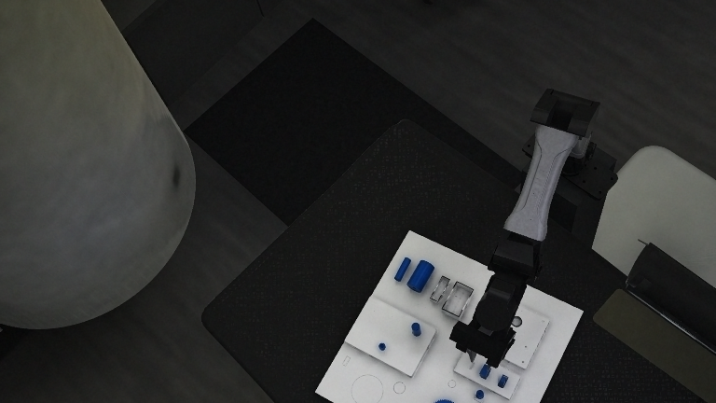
Input: Which has more distance from the camera: the spot at pixel [688, 191] or the large blue cylinder at [420, 277]?
Output: spot at pixel [688, 191]
Input: How far is the spot at pixel [419, 115] from me, looking through this camera? In m, please. Just the number.
Output: 2.7
Input: Any idea how far the large blue cylinder at [420, 277] is from the spot at pixel [582, 128]? In m, please. Just the number.
Output: 0.5
Input: Identify the one closer to the camera: the spot at pixel [299, 286] or the spot at pixel [582, 128].
Output: spot at pixel [582, 128]
Input: So is the spot at pixel [585, 218] further from the camera than 3.2 m, would you say? (Y/N)
Output: N.
Input: How far do you reckon the spot at pixel [326, 72] is from the spot at pixel [585, 218]? In m, please. Just the number.
Output: 1.3
